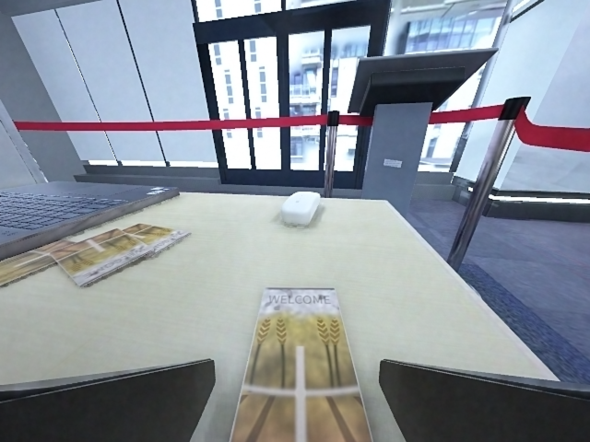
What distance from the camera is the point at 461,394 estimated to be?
0.040 m

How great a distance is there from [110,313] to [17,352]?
37 millimetres

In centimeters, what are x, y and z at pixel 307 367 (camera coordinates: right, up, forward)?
(0.6, -7.3, 8.8)

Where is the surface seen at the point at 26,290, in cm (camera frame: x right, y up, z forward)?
(-20.9, -5.4, 13.8)

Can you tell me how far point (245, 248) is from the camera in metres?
0.190

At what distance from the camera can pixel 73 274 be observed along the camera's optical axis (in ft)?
0.489

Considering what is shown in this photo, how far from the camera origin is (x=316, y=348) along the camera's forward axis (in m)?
0.096

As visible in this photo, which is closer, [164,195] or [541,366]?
[541,366]

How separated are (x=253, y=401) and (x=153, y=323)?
0.081m

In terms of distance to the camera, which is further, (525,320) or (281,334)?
(525,320)

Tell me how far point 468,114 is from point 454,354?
1.081 meters

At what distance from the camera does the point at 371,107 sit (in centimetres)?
80.1

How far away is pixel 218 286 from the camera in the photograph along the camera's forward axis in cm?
14.0

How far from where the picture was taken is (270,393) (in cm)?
7.9

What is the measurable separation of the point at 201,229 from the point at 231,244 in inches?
2.47

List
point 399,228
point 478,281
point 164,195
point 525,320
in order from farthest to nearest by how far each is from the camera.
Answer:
point 478,281, point 525,320, point 164,195, point 399,228

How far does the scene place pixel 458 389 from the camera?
0.135ft
